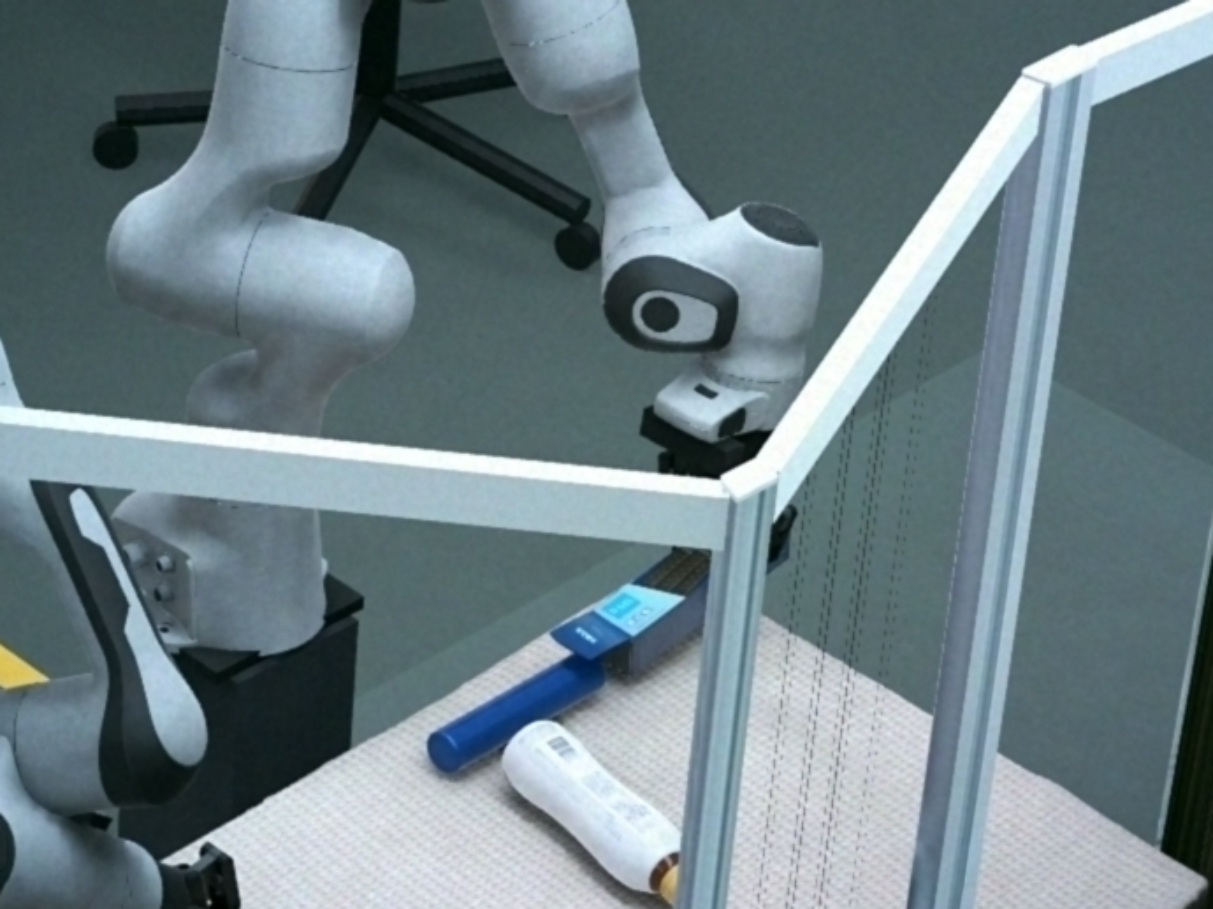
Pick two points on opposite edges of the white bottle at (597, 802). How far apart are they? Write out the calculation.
Real span ~ 5.5 cm
Edge pixels: (571, 832), (617, 780)
Span in pixels = sqrt((617 - 571)**2 + (832 - 780)**2) = 69 px
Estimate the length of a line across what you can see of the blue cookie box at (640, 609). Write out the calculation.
Real span ~ 6.5 cm
Edge pixels: (625, 585), (667, 650)
Span in pixels = sqrt((667 - 625)**2 + (650 - 585)**2) = 77 px
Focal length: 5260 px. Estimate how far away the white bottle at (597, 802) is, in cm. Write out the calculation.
Distance = focal length * real span / span in pixels = 5260 * 5.5 / 69 = 419.3 cm
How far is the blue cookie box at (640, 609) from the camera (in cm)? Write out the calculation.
Distance = focal length * real span / span in pixels = 5260 * 6.5 / 77 = 444.0 cm
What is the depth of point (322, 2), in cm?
415.3
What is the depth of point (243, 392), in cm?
429.5
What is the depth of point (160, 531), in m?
4.409
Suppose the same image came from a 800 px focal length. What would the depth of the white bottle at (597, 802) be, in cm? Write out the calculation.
Distance = focal length * real span / span in pixels = 800 * 5.5 / 69 = 63.8 cm
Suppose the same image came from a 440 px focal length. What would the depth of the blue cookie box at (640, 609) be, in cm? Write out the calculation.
Distance = focal length * real span / span in pixels = 440 * 6.5 / 77 = 37.1 cm
